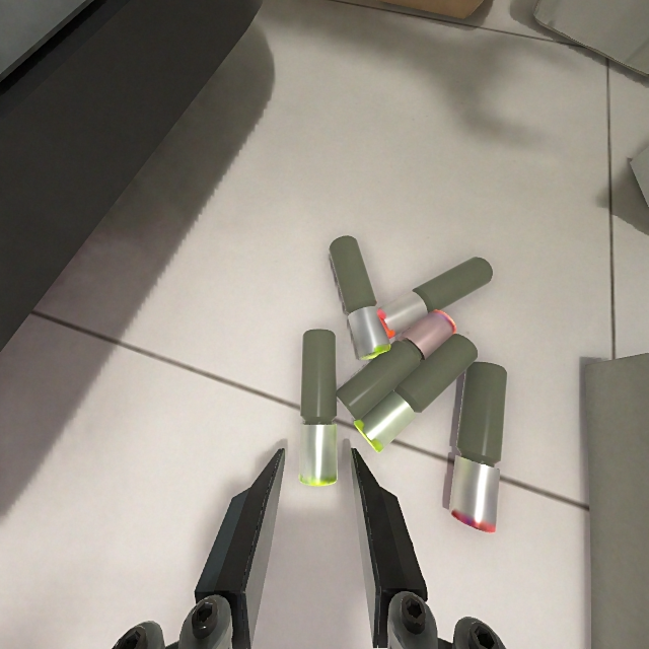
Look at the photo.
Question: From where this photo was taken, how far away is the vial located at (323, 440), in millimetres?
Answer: 125 mm.

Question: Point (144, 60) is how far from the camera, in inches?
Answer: 4.4 in.

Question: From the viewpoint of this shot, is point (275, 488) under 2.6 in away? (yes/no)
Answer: No.

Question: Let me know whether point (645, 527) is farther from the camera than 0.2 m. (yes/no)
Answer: No.

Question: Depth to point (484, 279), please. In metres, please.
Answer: 0.154 m.

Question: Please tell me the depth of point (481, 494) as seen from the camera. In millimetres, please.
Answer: 117 mm.

